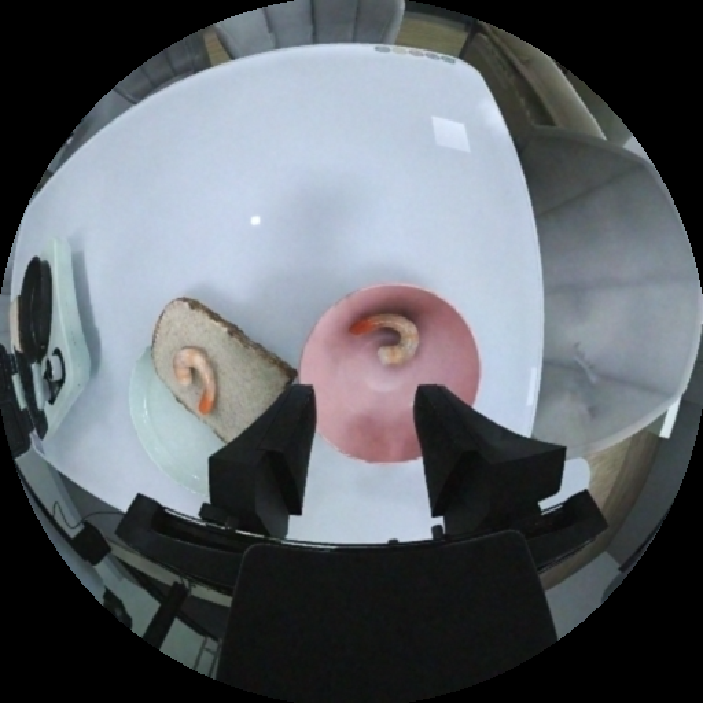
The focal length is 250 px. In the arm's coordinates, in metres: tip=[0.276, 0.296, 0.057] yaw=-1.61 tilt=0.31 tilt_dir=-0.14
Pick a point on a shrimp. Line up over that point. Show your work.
Shrimp: pixel (404, 345)
Spot straight below the gripper: (357, 368)
Gap right in the picture ≈ 0.037 m
Gap up in the picture ≈ 0.021 m
Picture right, in the arm's axes = (cos(yaw), sin(yaw)) = (cos(-1.61), sin(-1.61)) = (-0.039, -0.999)
Picture up, in the arm's axes = (-sin(yaw), cos(yaw)) = (0.999, -0.039)
Move = gap right × picture right + gap up × picture up = 0.037 × (-0.039, -0.999) + 0.021 × (0.999, -0.039) = (0.020, -0.038) m
Target = tip + move = (0.276, 0.296) + (0.020, -0.038) = (0.296, 0.258) m
Distance to move = √(0.020² + (-0.038)²) = 0.043 m
Lined up already (within 0.02 m)? 0.043 ≥ 0.02, so no
